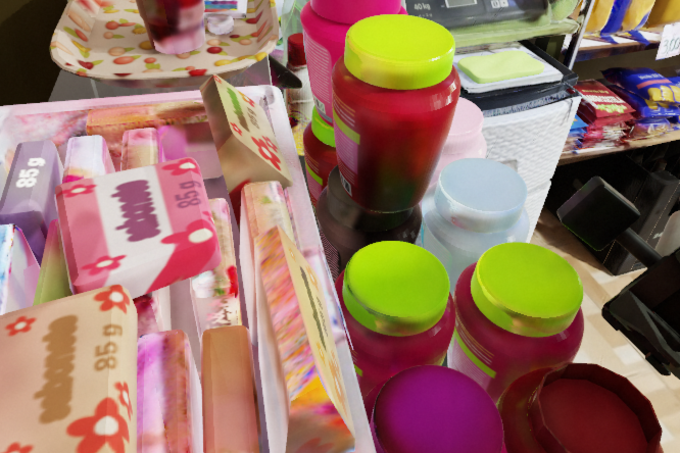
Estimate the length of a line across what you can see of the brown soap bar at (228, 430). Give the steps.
True span ≈ 2.3 cm
Endpoints: (203, 433), (260, 427)
Span in pixels = √((260 - 203)² + (433 - 427)²) = 57 px
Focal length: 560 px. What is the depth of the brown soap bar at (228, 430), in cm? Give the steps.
Depth = focal length · true span / span in pixels = 560 · 2.3 / 57 = 22.6 cm
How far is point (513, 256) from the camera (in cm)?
48.1
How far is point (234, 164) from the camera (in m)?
0.321
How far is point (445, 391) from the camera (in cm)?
39.0
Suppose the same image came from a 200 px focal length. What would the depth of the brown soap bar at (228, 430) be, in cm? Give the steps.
Depth = focal length · true span / span in pixels = 200 · 2.3 / 57 = 8.1 cm
